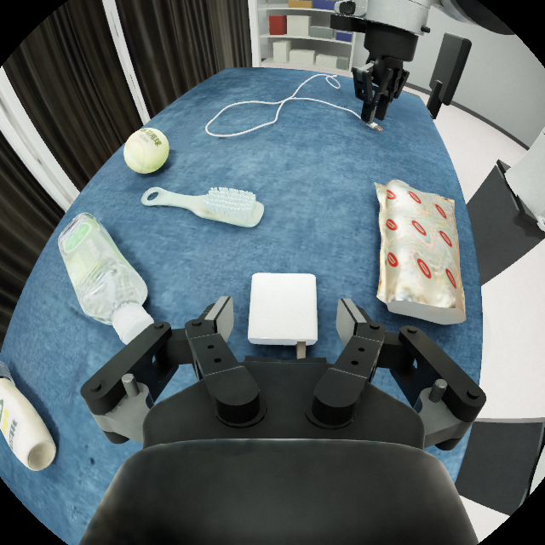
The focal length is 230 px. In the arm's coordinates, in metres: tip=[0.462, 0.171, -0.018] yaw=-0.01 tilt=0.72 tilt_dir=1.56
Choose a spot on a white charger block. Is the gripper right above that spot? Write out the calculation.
White charger block: pixel (271, 295)
Where the gripper would land: (284, 316)
Gap right in the picture ~ -0.010 m
Gap up in the picture ~ 0.017 m
Picture right, in the arm's axes = (cos(yaw), sin(yaw)) = (cos(-0.01), sin(-0.01)) = (1.000, -0.010)
Picture up, in the arm's axes = (-sin(yaw), cos(yaw)) = (0.010, 1.000)
Move = gap right * picture right + gap up * picture up = -0.010 * (1.000, -0.010) + 0.017 * (0.010, 1.000) = (-0.010, 0.017) m
Target = tip + move = (0.462, 0.171) + (-0.010, 0.017) = (0.452, 0.188) m
Distance to move = sqrt((-0.010)**2 + 0.017**2) = 0.01972 m
Lined up (within 0.02 m)? 0.01972 < 0.02, so yes
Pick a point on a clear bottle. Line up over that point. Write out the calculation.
Clear bottle: pixel (100, 260)
Where the gripper would land: (284, 316)
Gap right in the picture ~ -0.151 m
Gap up in the picture ~ 0.029 m
Picture right, in the arm's axes = (cos(yaw), sin(yaw)) = (cos(-0.01), sin(-0.01)) = (1.000, -0.010)
Picture up, in the arm's axes = (-sin(yaw), cos(yaw)) = (0.010, 1.000)
Move = gap right * picture right + gap up * picture up = -0.151 * (1.000, -0.010) + 0.029 * (0.010, 1.000) = (-0.151, 0.031) m
Target = tip + move = (0.462, 0.171) + (-0.151, 0.031) = (0.311, 0.202) m
Distance to move = sqrt((-0.151)**2 + 0.031**2) = 0.154 m
Lined up before the move (within 0.02 m)? 0.154 >= 0.02, so no
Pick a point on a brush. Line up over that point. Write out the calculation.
Brush: pixel (234, 204)
Where the gripper would land: (284, 316)
Gap right in the picture ~ -0.049 m
Gap up in the picture ~ 0.111 m
Picture right, in the arm's axes = (cos(yaw), sin(yaw)) = (cos(-0.01), sin(-0.01)) = (1.000, -0.010)
Picture up, in the arm's axes = (-sin(yaw), cos(yaw)) = (0.010, 1.000)
Move = gap right * picture right + gap up * picture up = -0.049 * (1.000, -0.010) + 0.111 * (0.010, 1.000) = (-0.048, 0.111) m
Target = tip + move = (0.462, 0.171) + (-0.048, 0.111) = (0.414, 0.282) m
Distance to move = sqrt((-0.048)**2 + 0.111**2) = 0.121 m
Lined up before the move (within 0.02 m)? 0.121 >= 0.02, so no
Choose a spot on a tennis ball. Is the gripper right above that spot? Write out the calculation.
Tennis ball: pixel (148, 151)
Where the gripper would land: (284, 316)
Gap right in the picture ~ -0.171 m
Gap up in the picture ~ 0.192 m
Picture right, in the arm's axes = (cos(yaw), sin(yaw)) = (cos(-0.01), sin(-0.01)) = (1.000, -0.010)
Picture up, in the arm's axes = (-sin(yaw), cos(yaw)) = (0.010, 1.000)
Move = gap right * picture right + gap up * picture up = -0.171 * (1.000, -0.010) + 0.192 * (0.010, 1.000) = (-0.169, 0.194) m
Target = tip + move = (0.462, 0.171) + (-0.169, 0.194) = (0.293, 0.365) m
Distance to move = sqrt((-0.169)**2 + 0.194**2) = 0.257 m
Lined up (within 0.02 m)? 0.257 >= 0.02, so no
